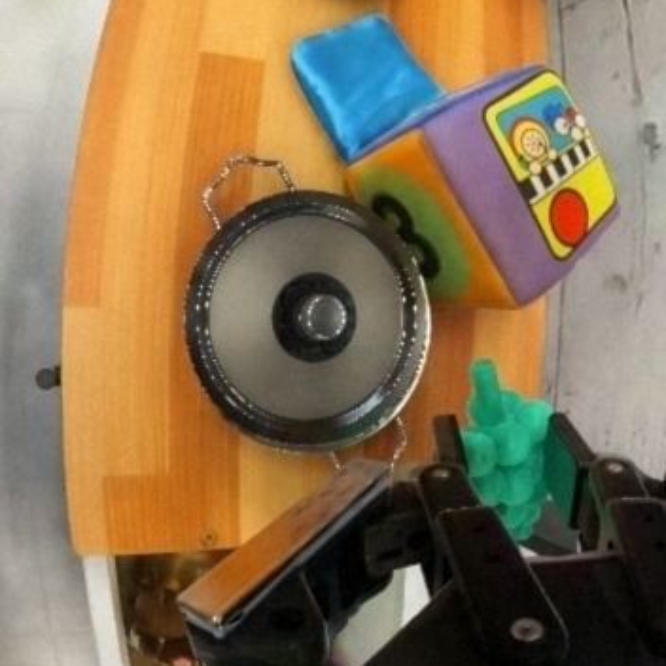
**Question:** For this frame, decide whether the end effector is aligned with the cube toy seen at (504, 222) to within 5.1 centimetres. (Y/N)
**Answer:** N

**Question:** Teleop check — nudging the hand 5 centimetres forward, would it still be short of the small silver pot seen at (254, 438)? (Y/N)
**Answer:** N

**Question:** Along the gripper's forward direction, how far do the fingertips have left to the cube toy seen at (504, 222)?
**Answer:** about 3.7 centimetres

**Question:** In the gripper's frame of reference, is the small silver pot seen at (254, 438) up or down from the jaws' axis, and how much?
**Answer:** down 1.1 centimetres

